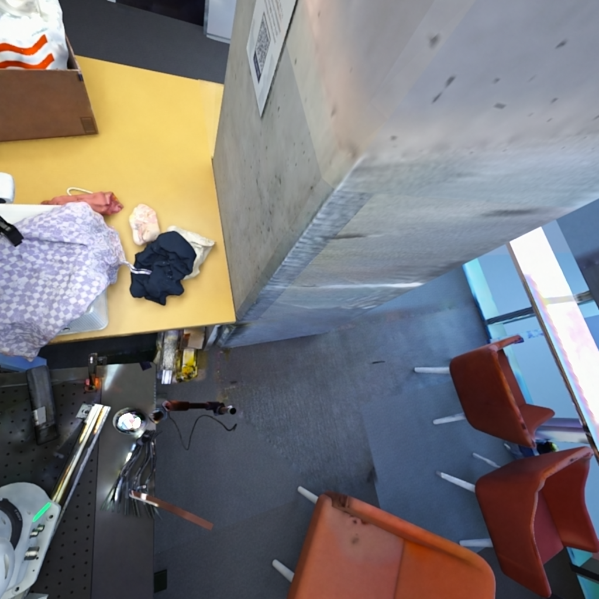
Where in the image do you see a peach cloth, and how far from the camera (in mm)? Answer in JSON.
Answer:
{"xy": [144, 223], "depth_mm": 1103}

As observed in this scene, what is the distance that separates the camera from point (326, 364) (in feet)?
6.76

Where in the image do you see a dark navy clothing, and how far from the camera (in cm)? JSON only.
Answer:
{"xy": [177, 255], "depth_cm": 105.3}

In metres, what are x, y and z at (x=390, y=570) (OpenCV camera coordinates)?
(0.424, 1.265, 1.384)

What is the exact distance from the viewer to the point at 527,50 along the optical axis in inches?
12.31

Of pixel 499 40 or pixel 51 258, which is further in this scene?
pixel 51 258

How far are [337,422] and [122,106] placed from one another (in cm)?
205.1

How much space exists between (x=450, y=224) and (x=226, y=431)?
5.146 ft

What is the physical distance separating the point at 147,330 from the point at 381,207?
2.916 feet

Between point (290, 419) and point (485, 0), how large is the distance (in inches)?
74.74

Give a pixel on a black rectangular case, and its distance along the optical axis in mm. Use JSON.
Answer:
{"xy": [43, 393], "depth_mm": 780}

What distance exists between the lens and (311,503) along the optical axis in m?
1.74

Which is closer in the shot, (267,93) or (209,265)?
(267,93)

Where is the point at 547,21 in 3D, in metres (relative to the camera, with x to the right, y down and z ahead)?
(0.240, -0.269, 0.287)

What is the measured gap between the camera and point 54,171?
1102 mm

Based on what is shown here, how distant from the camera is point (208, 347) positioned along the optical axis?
5.570 ft

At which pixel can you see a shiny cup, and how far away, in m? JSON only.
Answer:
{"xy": [128, 416], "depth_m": 0.815}

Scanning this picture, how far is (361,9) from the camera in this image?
1.183 feet

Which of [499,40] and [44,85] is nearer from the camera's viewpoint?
[499,40]

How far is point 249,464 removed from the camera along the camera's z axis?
168.9cm

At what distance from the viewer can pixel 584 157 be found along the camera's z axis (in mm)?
545
